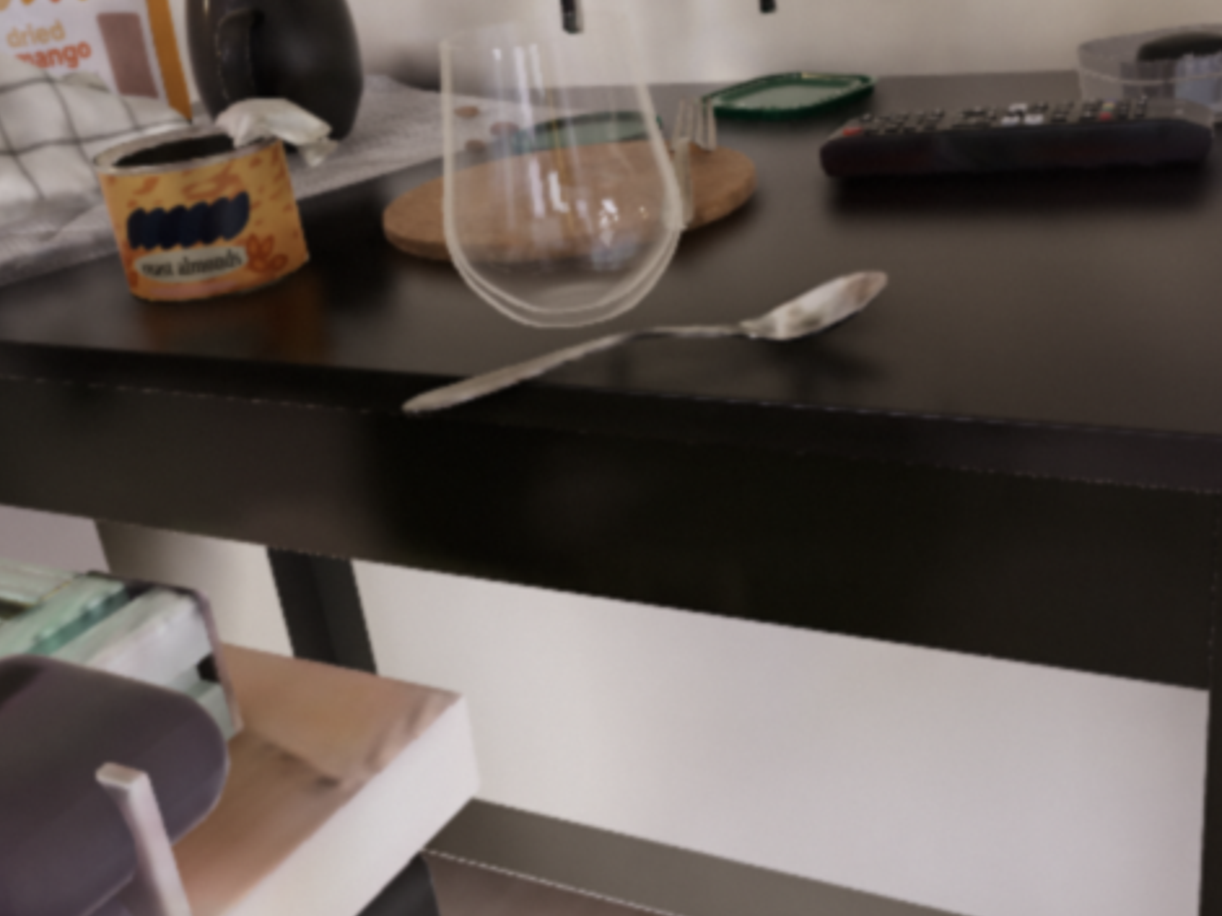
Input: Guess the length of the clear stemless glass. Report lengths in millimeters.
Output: 123 mm
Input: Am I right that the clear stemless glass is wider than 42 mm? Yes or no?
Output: Yes
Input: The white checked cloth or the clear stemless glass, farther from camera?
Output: The white checked cloth
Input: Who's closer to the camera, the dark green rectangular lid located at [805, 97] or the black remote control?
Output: The black remote control
